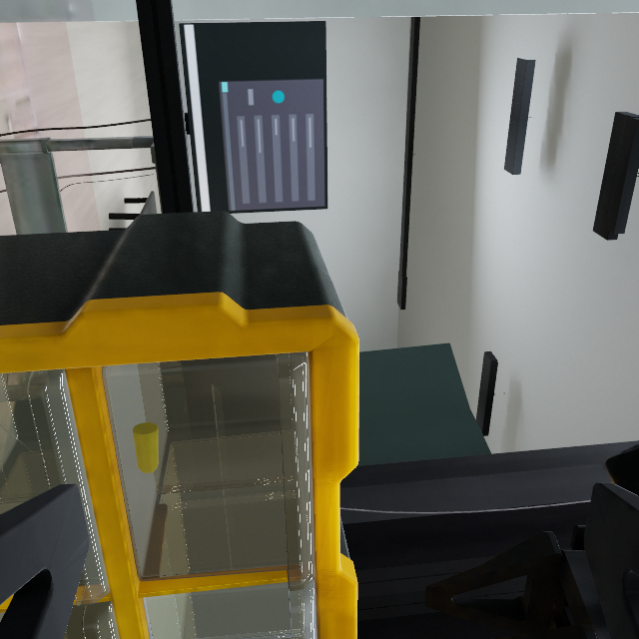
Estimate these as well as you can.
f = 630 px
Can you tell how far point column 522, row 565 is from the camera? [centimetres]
35.3 cm.
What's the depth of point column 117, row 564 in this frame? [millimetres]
282 mm.
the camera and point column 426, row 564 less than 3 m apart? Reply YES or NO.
YES.
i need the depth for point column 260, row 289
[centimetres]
27.3 cm.
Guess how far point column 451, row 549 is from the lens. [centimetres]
186.3 cm.
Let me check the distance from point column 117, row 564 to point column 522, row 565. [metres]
0.216 m.
